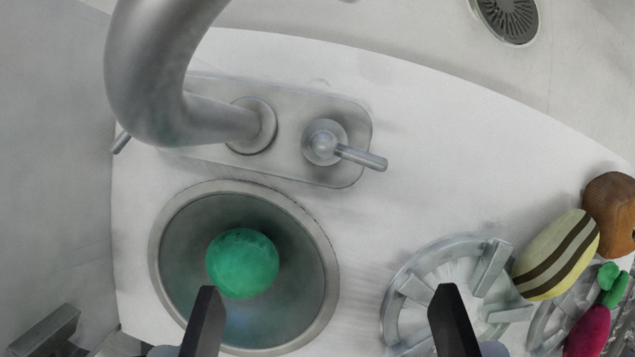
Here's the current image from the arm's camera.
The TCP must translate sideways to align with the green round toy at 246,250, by 6 cm to the left.
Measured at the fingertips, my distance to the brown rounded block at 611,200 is 24 cm.
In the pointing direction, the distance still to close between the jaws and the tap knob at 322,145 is 4 cm.
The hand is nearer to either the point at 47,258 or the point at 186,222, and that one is the point at 186,222.
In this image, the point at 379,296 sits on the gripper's right.
